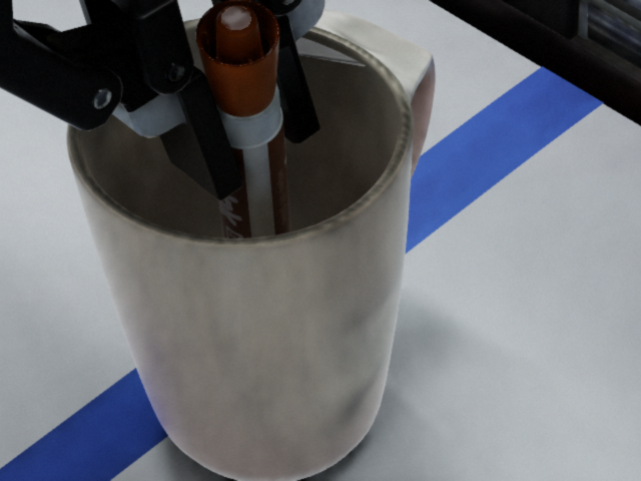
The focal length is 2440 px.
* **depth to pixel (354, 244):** 0.559 meters
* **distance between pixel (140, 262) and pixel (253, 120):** 0.042 meters
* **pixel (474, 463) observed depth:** 0.634 meters
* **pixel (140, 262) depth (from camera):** 0.561 meters
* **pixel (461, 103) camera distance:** 0.729 meters
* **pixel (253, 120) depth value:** 0.561 meters
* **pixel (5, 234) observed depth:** 0.697 meters
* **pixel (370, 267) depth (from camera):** 0.571 meters
